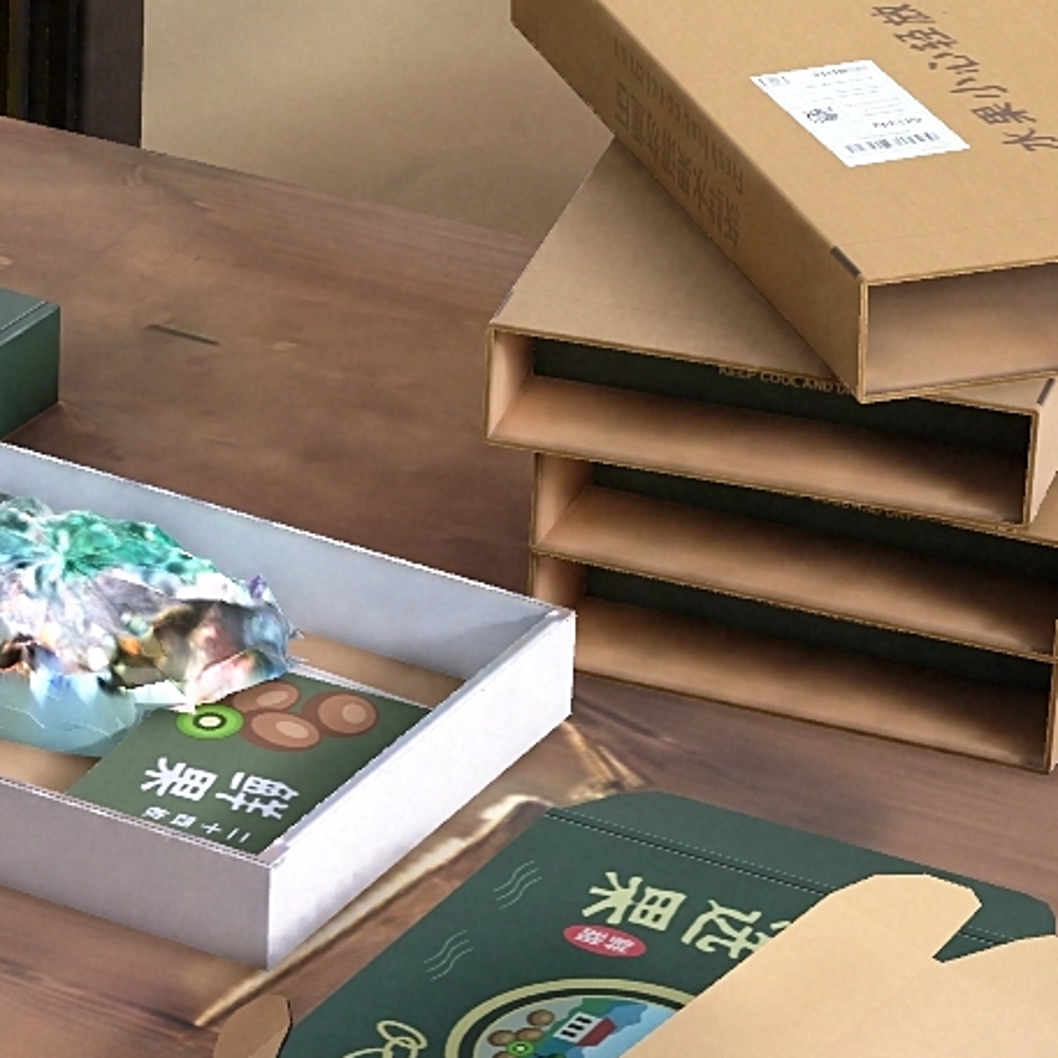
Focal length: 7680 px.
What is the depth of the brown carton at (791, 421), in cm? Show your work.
Real size: about 29.9 cm
Edges: (522, 274), (978, 524)
Apparent size = sqrt((978 - 522)^2 + (524 - 274)^2) = 520 px
Depth = focal length * real size / apparent size = 7680 * 29.9 / 520 = 441.6 cm
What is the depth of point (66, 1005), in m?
4.097
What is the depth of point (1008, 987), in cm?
379.1
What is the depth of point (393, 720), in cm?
432.2
